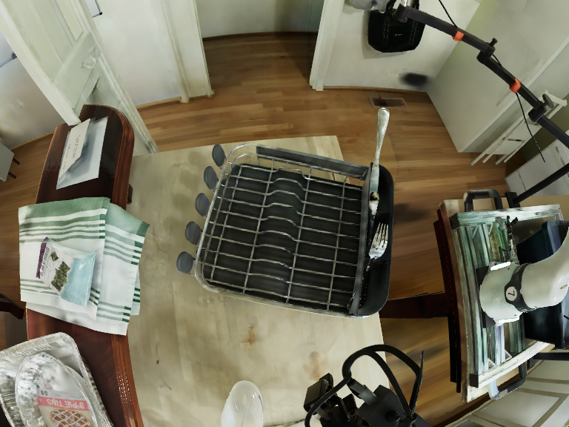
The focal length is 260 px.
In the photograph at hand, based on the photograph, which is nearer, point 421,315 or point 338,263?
point 338,263

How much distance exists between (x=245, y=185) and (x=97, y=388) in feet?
1.799

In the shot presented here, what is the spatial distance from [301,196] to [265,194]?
0.085 m

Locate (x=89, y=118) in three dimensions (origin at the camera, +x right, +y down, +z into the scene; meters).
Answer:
(-0.499, -0.241, 0.511)

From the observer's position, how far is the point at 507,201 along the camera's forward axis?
2.298 ft

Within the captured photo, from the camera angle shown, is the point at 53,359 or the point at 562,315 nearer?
the point at 53,359

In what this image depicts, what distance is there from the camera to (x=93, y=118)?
1.690 feet

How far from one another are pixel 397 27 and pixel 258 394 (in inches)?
80.61

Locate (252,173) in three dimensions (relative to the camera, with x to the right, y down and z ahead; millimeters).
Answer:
(-78, -96, 629)

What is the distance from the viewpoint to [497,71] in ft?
1.263

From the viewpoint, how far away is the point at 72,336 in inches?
13.64

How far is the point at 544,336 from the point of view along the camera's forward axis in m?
0.433

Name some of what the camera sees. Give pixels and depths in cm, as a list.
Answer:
- silver fork (373, 255): 44.5 cm
- silver utensil (380, 138): 49.3 cm
- dish rack (183, 259): 44.8 cm
- light teal pack (77, 279): 34.6 cm
- papers (77, 144): 48.3 cm

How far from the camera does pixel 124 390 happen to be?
0.332 metres

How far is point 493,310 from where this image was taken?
0.497 m

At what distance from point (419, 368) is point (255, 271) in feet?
1.375

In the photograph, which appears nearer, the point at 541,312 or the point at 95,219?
the point at 95,219

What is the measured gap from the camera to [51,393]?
0.925 ft
